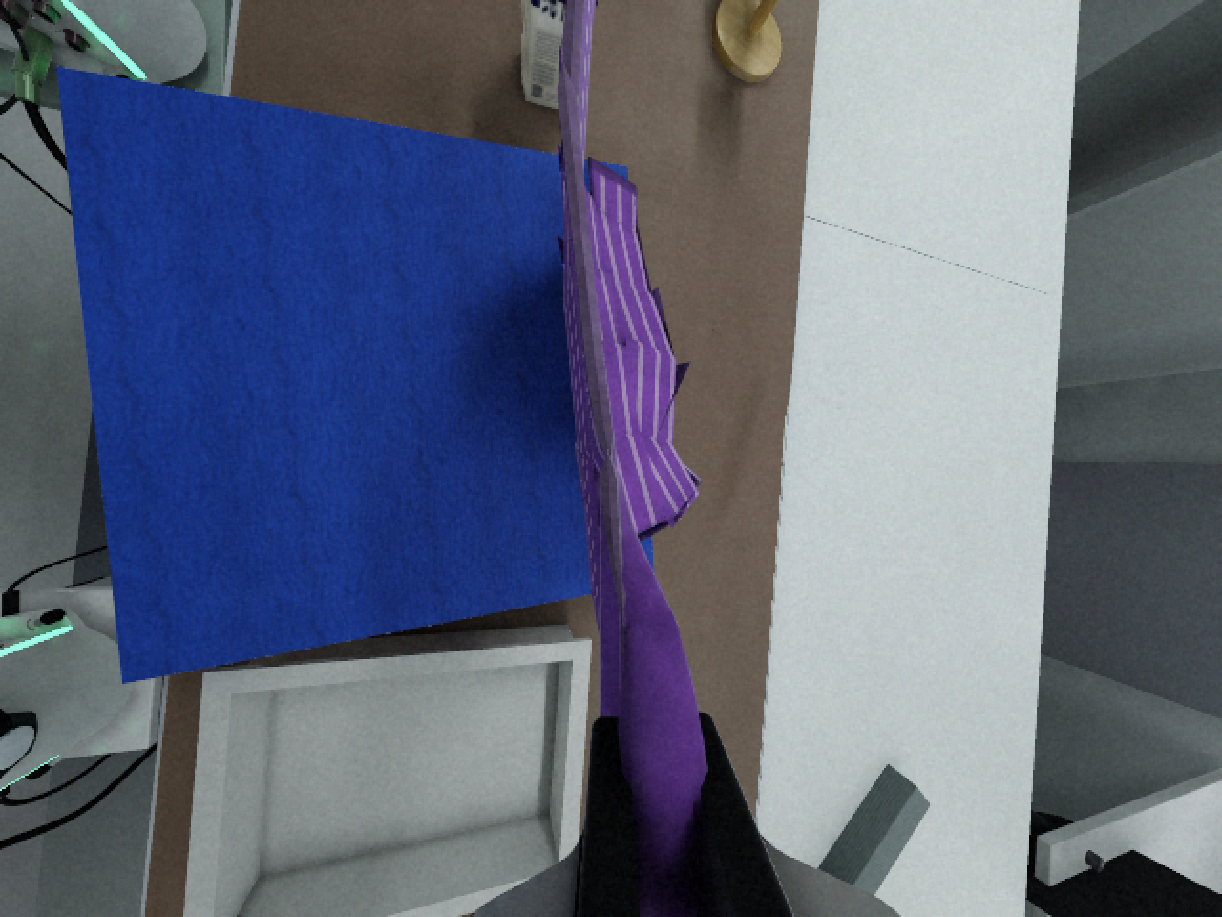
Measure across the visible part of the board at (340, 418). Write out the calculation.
Physical span ~ 49.9 cm
Edge pixels: (307, 110), (364, 638)
Apparent span = sqrt((364 - 307)**2 + (638 - 110)**2) = 531 px
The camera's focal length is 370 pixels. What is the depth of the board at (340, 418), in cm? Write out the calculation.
Depth = focal length * physical span / apparent span = 370 * 49.9 / 531 = 34.8 cm
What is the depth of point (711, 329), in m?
0.591
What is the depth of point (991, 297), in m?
0.805
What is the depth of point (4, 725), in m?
0.348
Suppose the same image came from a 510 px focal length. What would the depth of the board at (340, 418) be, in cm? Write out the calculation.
Depth = focal length * physical span / apparent span = 510 * 49.9 / 531 = 47.9 cm
